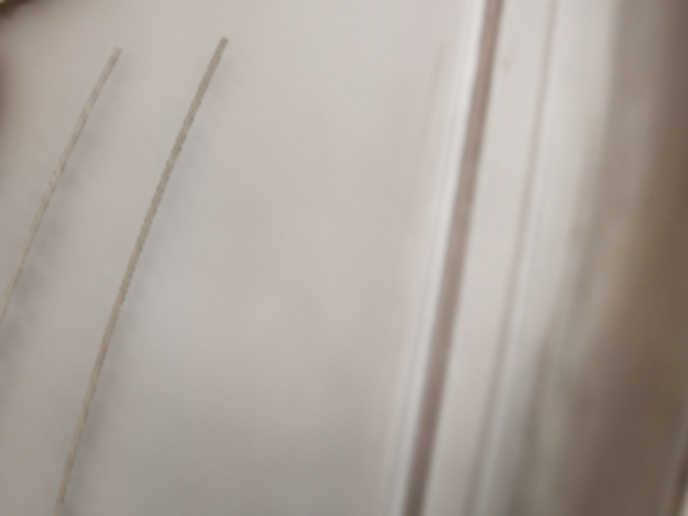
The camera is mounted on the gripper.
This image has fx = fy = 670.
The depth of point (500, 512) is 138 mm.
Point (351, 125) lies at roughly 136 mm from the camera.
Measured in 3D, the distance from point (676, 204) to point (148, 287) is 109 mm.
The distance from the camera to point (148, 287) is 139 mm.
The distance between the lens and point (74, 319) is 140 mm.
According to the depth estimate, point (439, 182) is 136 mm from the camera.
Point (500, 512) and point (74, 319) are 104 mm apart.
